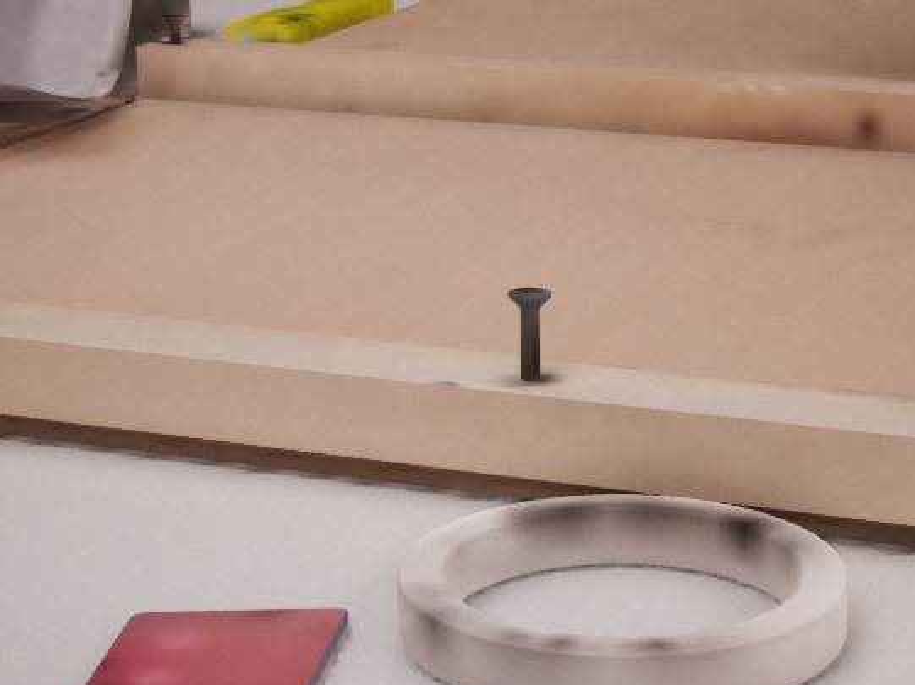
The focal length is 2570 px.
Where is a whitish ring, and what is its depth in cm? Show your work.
Position in the image: (481, 560)
Endpoints: (397, 604), (847, 604)
Span in the image = 847 - 397 = 450 px
Physical span ~ 6.1 cm
Depth = focal length * physical span / span in the image = 2570 * 6.1 / 450 = 34.8 cm
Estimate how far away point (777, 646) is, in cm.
33.8
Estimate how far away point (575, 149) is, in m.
0.664
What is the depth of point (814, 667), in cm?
34.5
